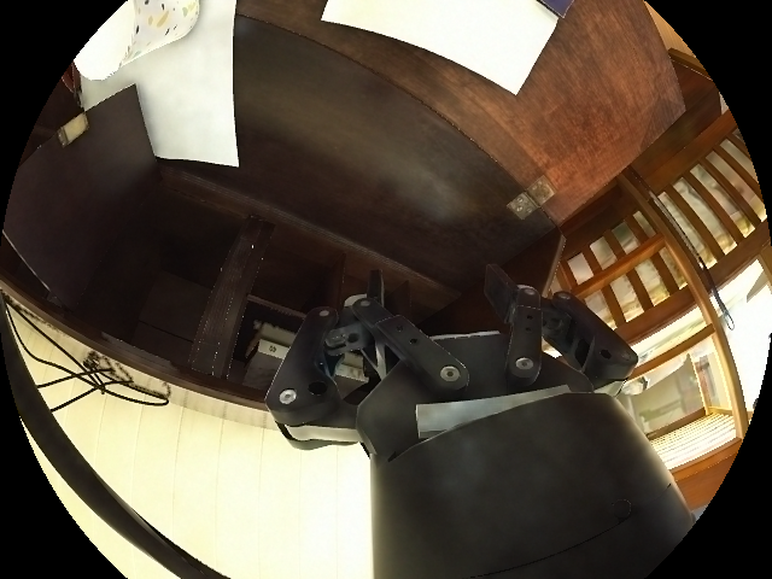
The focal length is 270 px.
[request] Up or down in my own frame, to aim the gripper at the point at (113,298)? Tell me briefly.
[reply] Go down.
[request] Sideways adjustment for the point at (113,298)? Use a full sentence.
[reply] The arm's lateral step to align the jaws with the point at (113,298) is 16.5 in to the left.
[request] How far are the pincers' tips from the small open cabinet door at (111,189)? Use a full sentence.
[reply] The distance separating the small open cabinet door from the fingertips is 14.0 in.
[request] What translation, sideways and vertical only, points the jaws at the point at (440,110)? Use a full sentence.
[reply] Before approaching the point at (440,110), the arm must first move 1.2 in to the right and 5.1 in up.
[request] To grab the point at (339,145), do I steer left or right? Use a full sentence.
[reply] To line up with the point at (339,145), the gripper must shift left.
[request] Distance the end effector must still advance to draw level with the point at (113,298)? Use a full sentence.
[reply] The gripper's remaining advance to be level with the point at (113,298) is 2.3 in.
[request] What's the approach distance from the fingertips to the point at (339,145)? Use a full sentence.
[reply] In the gripper's forward direction, the gap from the tips to the point at (339,145) measures 6.4 in.
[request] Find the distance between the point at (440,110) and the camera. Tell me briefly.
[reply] The point at (440,110) is at a depth of 9.2 in.
